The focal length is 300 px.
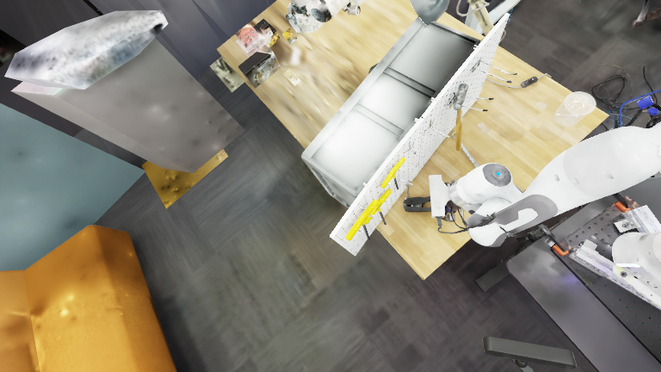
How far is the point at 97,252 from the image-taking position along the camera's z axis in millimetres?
1814

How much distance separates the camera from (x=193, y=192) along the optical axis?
7.479ft

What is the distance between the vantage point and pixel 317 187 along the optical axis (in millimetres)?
2075

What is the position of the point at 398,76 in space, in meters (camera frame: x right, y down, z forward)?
(0.204, -0.328, 0.904)

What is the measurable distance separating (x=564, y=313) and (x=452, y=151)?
0.64 meters

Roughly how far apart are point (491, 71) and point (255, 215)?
5.302ft

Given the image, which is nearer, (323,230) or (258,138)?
(323,230)

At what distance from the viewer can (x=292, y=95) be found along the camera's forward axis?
1.45m

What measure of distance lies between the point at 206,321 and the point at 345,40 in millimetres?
1863

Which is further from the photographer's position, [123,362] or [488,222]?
[123,362]

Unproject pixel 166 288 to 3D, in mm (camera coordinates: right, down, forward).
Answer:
(-1125, 700, 2079)

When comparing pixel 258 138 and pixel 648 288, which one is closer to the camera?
pixel 648 288

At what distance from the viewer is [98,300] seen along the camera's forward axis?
5.563 feet

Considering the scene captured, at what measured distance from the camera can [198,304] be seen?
78.44 inches

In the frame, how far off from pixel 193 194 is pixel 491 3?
8.636 feet

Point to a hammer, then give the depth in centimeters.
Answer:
[459, 125], 98.0 centimeters

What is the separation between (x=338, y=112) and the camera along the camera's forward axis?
895 millimetres

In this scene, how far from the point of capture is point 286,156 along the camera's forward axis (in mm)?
2205

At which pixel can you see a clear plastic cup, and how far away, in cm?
(565, 120), 109.3 cm
